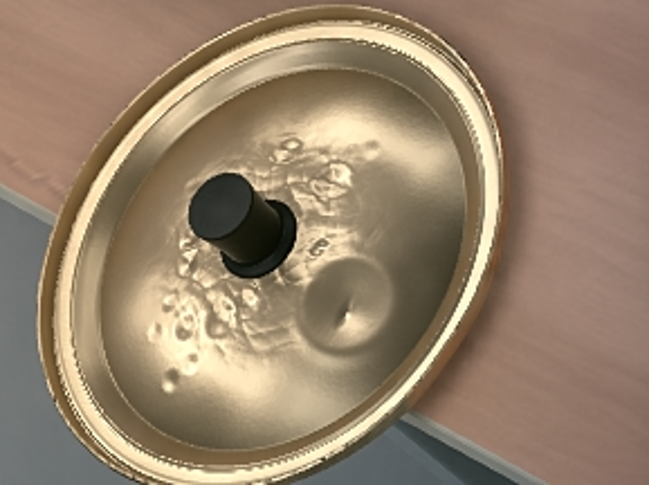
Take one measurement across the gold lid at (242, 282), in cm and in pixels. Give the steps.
Real size ≈ 17.0 cm
Edge pixels: (81, 444), (464, 60)
Size in pixels = √((464 - 81)² + (444 - 60)²) = 542 px
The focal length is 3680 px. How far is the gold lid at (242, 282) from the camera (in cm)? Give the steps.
Distance from the camera = focal length × real size / size in pixels = 3680 × 17.0 / 542 = 115.4 cm
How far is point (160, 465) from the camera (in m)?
1.134
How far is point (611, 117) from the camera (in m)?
1.106
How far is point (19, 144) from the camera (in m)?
1.240
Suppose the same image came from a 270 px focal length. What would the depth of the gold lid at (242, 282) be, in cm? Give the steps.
Distance from the camera = focal length × real size / size in pixels = 270 × 17.0 / 542 = 8.5 cm
